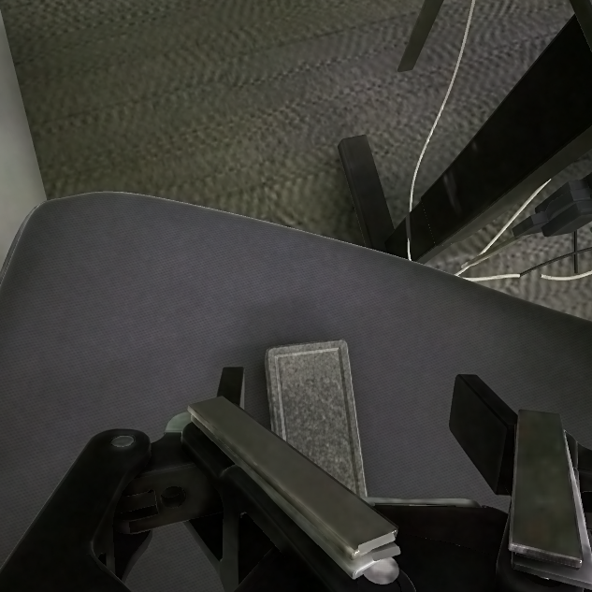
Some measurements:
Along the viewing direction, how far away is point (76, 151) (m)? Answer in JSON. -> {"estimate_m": 1.114}
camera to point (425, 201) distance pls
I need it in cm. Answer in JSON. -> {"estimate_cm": 78.4}
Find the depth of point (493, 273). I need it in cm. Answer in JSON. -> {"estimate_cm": 112.3}
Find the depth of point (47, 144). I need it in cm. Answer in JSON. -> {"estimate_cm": 111.3}
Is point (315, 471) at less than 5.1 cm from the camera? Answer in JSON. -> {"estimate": false}
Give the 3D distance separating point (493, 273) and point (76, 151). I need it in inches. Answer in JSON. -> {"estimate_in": 39.5}
